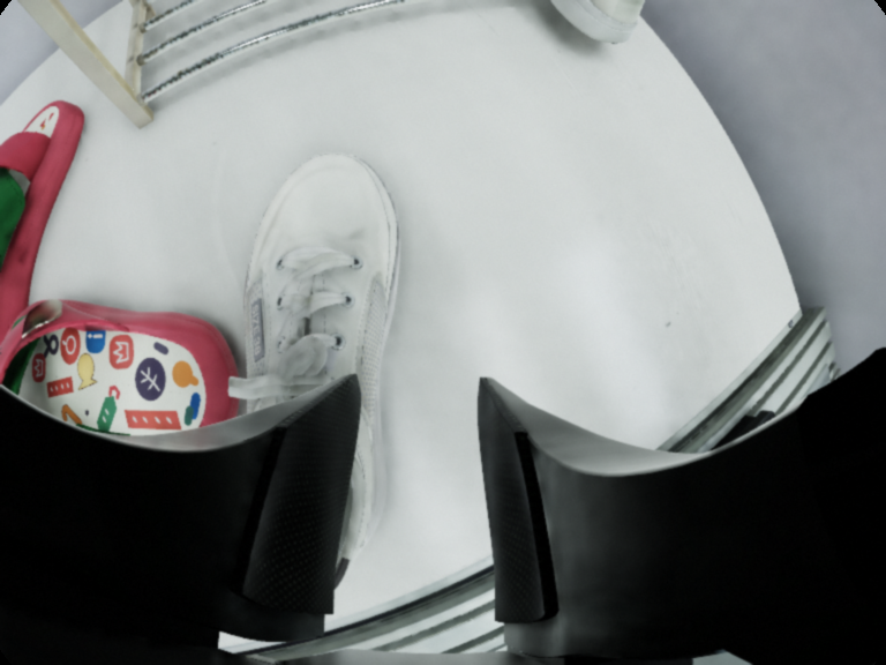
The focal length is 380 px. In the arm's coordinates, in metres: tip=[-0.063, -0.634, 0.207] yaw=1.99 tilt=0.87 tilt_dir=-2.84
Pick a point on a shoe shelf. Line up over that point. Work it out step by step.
Shoe shelf: pixel (135, 110)
Going straight down, the gripper lands at: (405, 364)
Error right in the picture ≈ -0.224 m
Error up in the picture ≈ 0.194 m
Picture right, in the arm's axes = (cos(yaw), sin(yaw)) = (cos(1.99), sin(1.99)) = (-0.407, 0.913)
Picture up, in the arm's axes = (-sin(yaw), cos(yaw)) = (-0.913, -0.407)
Move = error right × picture right + error up × picture up = -0.224 × (-0.407, 0.913) + 0.194 × (-0.913, -0.407) = (-0.086, -0.283) m
Goal = tip + move = (-0.063, -0.634) + (-0.086, -0.283) = (-0.149, -0.917) m
Distance to move = √((-0.086)² + (-0.283)²) = 0.296 m
Lined up already (within 0.02 m)? 0.296 ≥ 0.02, so no
